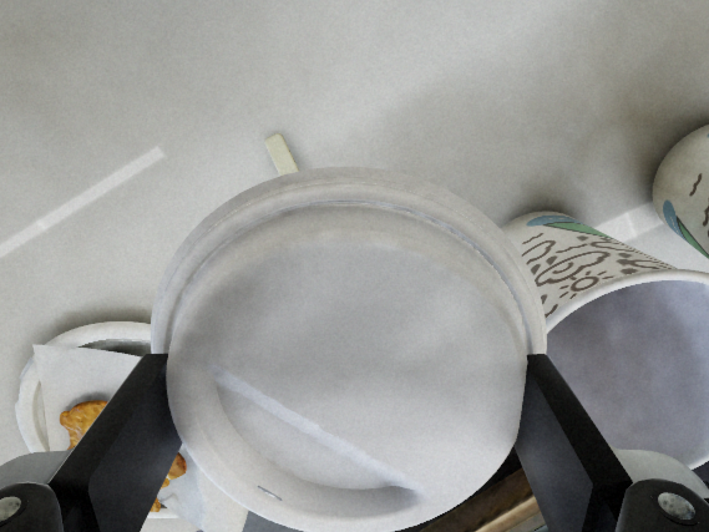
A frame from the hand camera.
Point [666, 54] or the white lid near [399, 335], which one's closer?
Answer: the white lid near [399, 335]
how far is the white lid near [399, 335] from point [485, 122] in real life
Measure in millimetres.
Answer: about 176 millimetres
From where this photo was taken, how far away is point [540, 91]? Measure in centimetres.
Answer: about 23.6 centimetres
